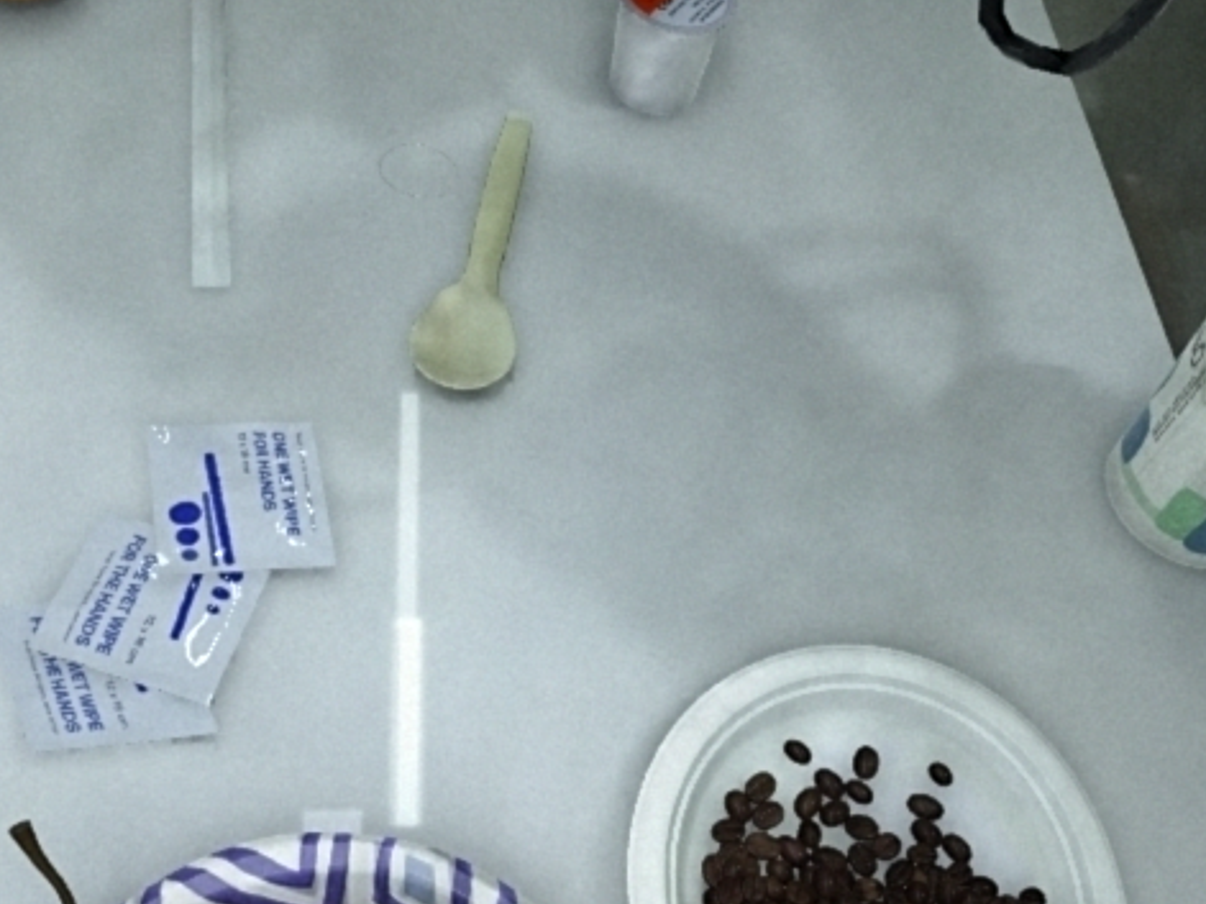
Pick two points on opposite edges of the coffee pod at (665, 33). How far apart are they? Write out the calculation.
Physical size ≈ 4.0 cm
Opposite edges: (619, 11), (709, 54)
Size in pixels = √((709 − 619)² + (54 − 11)²) = 100 px
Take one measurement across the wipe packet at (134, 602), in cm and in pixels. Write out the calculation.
Physical size ≈ 5.5 cm
Opposite edges: (66, 577), (237, 642)
Size in pixels = √((237 − 66)² + (642 − 577)²) = 183 px
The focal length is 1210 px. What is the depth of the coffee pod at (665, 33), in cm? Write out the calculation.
Depth = focal length × physical size ÷ size in pixels = 1210 × 4.0 ÷ 100 = 48.4 cm
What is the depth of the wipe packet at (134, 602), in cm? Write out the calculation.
Depth = focal length × physical size ÷ size in pixels = 1210 × 5.5 ÷ 183 = 36.4 cm
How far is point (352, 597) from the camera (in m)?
0.381
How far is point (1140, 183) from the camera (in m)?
1.899
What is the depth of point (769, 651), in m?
0.396
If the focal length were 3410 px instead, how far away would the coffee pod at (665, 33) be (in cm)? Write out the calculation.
Depth = focal length × physical size ÷ size in pixels = 3410 × 4.0 ÷ 100 = 136.4 cm
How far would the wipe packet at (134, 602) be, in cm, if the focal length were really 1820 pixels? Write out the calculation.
Depth = focal length × physical size ÷ size in pixels = 1820 × 5.5 ÷ 183 = 54.7 cm
